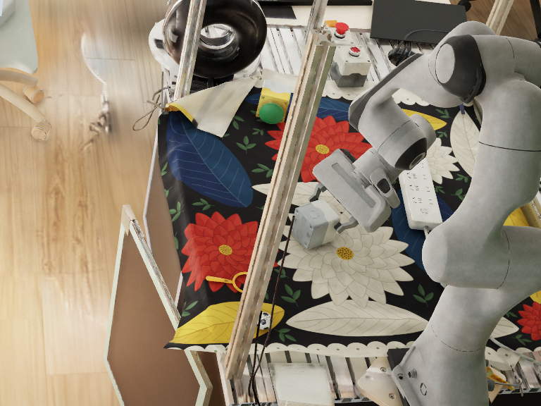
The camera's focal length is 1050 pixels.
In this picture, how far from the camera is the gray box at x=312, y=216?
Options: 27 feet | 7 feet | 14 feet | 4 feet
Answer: 7 feet
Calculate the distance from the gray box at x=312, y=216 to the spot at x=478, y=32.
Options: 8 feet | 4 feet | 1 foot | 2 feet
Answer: 2 feet
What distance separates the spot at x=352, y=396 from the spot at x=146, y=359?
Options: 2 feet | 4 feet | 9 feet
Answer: 2 feet
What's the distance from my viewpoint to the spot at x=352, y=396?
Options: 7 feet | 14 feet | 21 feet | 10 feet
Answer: 7 feet
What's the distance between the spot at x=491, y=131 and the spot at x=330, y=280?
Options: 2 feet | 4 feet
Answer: 2 feet
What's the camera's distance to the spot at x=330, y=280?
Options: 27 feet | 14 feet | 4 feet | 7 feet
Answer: 7 feet
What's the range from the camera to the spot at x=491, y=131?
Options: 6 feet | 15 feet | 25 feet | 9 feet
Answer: 6 feet
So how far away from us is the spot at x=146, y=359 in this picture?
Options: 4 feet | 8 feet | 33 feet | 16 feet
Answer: 8 feet
